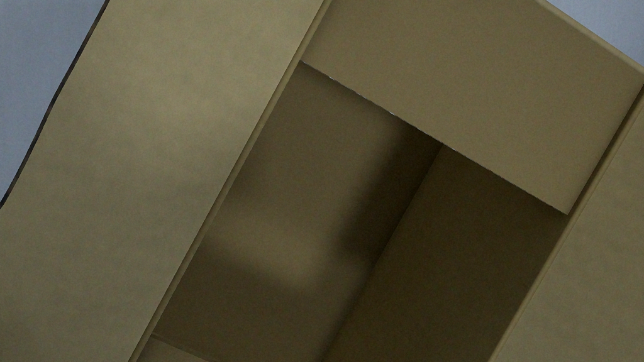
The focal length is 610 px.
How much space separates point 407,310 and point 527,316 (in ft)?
0.243

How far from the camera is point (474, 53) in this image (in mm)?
180

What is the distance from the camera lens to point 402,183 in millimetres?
311

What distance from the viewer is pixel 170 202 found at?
0.161 m

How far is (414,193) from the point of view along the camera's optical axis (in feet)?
1.028

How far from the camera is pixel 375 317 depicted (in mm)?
285

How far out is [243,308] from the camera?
307 millimetres

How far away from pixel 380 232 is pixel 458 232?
0.066m

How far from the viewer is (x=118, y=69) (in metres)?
0.139

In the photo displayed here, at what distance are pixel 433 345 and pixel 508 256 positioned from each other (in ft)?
0.150

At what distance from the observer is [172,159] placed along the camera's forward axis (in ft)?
0.514

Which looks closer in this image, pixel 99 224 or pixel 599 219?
pixel 99 224

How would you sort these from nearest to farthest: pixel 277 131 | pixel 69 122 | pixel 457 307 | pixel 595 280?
1. pixel 69 122
2. pixel 595 280
3. pixel 457 307
4. pixel 277 131

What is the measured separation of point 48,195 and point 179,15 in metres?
0.052

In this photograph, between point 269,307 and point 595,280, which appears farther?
point 269,307

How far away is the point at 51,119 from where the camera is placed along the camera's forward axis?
0.135 meters

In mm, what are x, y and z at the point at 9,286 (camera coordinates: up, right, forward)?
(-25, -74, 143)

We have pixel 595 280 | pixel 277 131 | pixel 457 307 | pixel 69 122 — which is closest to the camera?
pixel 69 122

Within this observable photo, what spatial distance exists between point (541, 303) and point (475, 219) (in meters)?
0.059

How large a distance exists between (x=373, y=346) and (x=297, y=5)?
0.167 m

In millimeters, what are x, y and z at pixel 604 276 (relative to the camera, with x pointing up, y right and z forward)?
(-29, 85, 183)

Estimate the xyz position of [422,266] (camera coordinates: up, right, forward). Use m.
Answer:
(-0.038, 0.044, 0.267)
